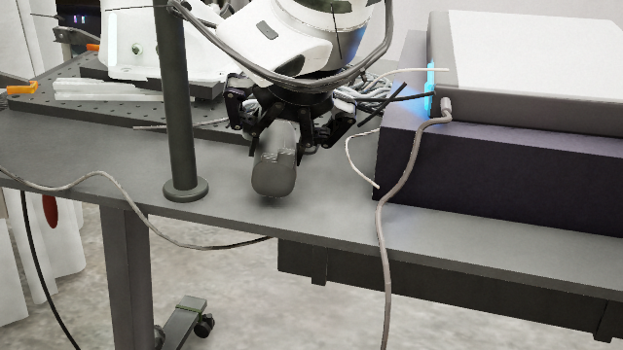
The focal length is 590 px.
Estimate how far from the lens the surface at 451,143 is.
607 millimeters.
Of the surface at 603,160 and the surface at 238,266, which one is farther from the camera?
The surface at 238,266.
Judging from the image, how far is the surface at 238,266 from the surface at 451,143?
1311 millimeters.
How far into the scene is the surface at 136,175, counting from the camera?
688 millimeters.
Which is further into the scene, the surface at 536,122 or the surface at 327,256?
The surface at 327,256.
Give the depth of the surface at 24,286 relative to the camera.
1681 millimeters.
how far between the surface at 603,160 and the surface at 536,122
75 millimeters.
